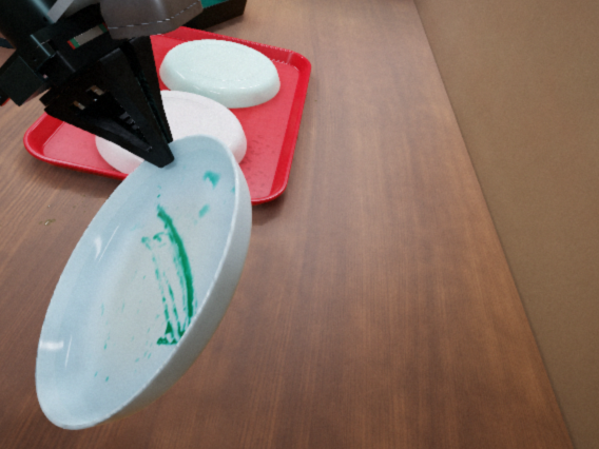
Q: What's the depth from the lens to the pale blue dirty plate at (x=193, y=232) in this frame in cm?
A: 29.3 cm.
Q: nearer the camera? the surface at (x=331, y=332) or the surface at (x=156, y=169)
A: The surface at (x=156, y=169).
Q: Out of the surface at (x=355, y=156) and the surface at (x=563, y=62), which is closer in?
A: The surface at (x=563, y=62).
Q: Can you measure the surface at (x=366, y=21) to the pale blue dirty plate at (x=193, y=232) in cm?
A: 89.6 cm.
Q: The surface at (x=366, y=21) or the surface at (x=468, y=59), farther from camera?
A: The surface at (x=366, y=21).
